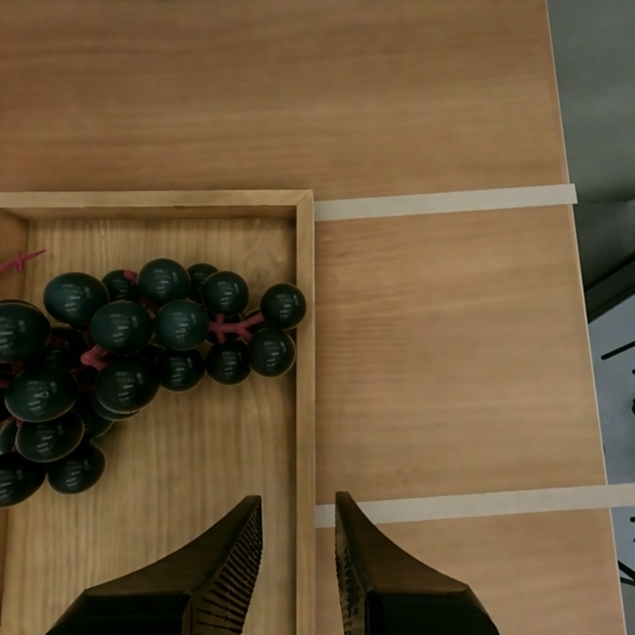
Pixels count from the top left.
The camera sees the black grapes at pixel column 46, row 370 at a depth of 108 millimeters.
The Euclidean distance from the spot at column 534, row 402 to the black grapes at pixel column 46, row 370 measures 220 millimeters.
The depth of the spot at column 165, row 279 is 121 millimeters.
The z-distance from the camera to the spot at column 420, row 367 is 167 millimeters.
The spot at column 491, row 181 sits 175 millimeters from the camera.
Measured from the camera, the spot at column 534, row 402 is 166 millimeters away.
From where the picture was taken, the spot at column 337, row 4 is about 183 millimeters away.
